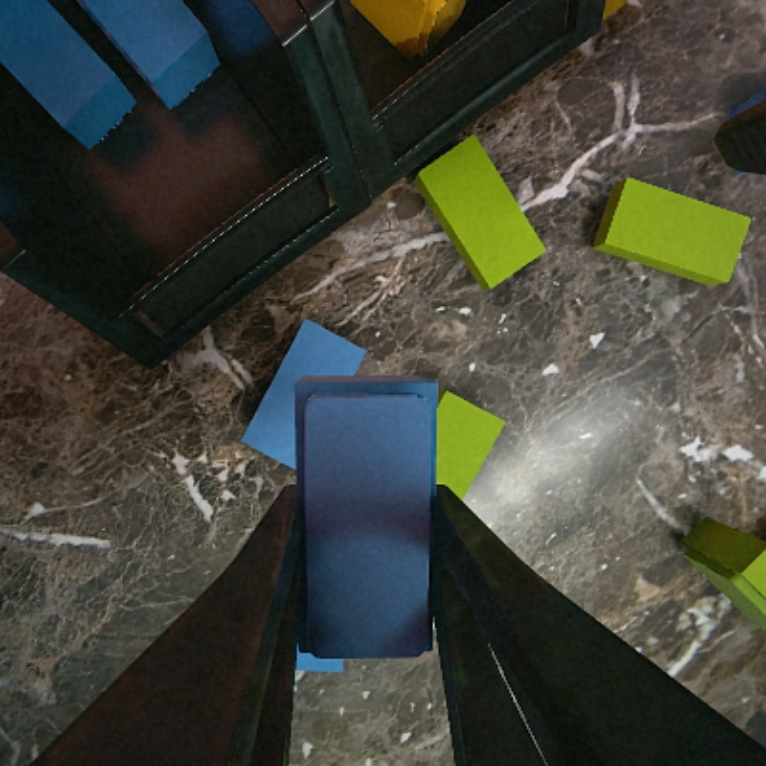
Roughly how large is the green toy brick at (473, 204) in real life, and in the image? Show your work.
True size ≈ 6.3 cm
Edges: (442, 156), (516, 271)
Apparent size = √((516 - 442)² + (271 - 156)²) = 137 px
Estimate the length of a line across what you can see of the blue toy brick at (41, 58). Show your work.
True size ≈ 3.1 cm
Edges: (19, 80), (72, 28)
Apparent size = √((72 - 19)² + (80 - 28)²) = 74 px
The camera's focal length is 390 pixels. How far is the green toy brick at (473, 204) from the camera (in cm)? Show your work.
Distance from the camera = focal length × true size / apparent size = 390 × 6.3 / 137 = 17.9 cm
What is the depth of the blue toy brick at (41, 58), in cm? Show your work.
Distance from the camera = focal length × true size / apparent size = 390 × 3.1 / 74 = 16.3 cm
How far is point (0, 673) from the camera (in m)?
0.211
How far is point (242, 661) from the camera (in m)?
0.046
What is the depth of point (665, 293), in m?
0.202
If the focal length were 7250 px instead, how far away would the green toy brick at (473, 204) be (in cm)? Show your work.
Distance from the camera = focal length × true size / apparent size = 7250 × 6.3 / 137 = 333.4 cm
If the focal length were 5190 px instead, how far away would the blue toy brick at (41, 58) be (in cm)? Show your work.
Distance from the camera = focal length × true size / apparent size = 5190 × 3.1 / 74 = 217.4 cm
